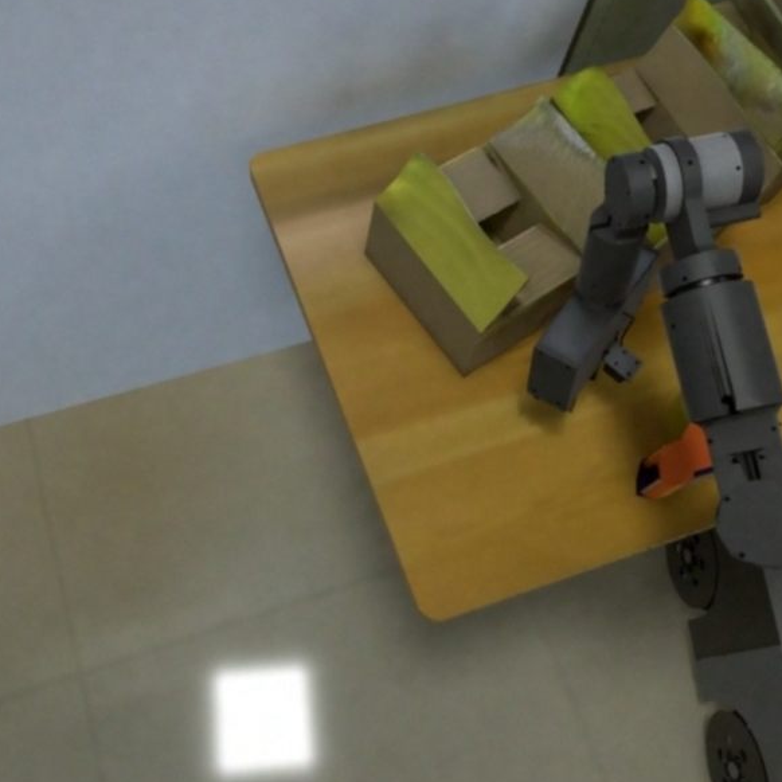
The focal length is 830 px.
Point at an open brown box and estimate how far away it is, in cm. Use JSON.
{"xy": [512, 253], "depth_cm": 87.5}
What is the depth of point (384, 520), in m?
0.852
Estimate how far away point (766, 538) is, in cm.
58.5
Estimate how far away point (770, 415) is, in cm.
58.6
